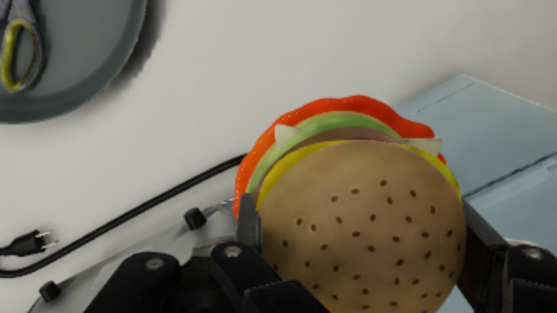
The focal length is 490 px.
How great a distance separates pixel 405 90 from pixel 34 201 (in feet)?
1.210

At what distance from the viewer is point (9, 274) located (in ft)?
1.577

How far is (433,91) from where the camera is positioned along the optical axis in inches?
16.55

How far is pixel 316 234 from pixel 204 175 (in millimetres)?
331

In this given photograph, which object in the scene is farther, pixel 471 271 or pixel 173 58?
pixel 173 58

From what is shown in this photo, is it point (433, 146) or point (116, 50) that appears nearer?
point (433, 146)

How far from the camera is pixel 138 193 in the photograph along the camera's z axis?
18.33 inches

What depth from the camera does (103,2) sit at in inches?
15.99

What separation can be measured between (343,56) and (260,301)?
1.182 ft

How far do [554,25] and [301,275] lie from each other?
399mm

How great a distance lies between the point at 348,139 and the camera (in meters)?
0.144

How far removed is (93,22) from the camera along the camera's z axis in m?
0.411

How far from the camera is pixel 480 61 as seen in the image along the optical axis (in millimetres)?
435

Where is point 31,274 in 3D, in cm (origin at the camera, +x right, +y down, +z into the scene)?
(-25.5, 12.1, 49.1)

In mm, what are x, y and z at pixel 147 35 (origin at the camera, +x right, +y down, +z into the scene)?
(-115, -106, 419)

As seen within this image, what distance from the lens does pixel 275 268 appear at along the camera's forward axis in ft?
0.453

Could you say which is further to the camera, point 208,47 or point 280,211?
point 208,47
